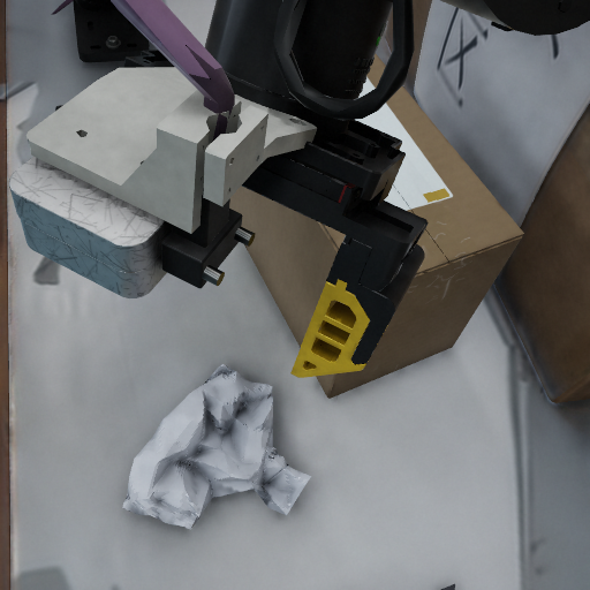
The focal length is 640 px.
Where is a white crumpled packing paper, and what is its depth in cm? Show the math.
Location: (211, 456)
Edge pixels: (184, 527), (271, 390)
Span in the image = sqrt((271 - 184)**2 + (527 - 390)**2) = 162 px
True span ~ 10.5 cm
Distance from the camera = focal length * true span / span in the image = 640 * 10.5 / 162 = 41.5 cm
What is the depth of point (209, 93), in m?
0.138
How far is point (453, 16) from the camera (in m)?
0.508
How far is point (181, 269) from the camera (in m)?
0.170
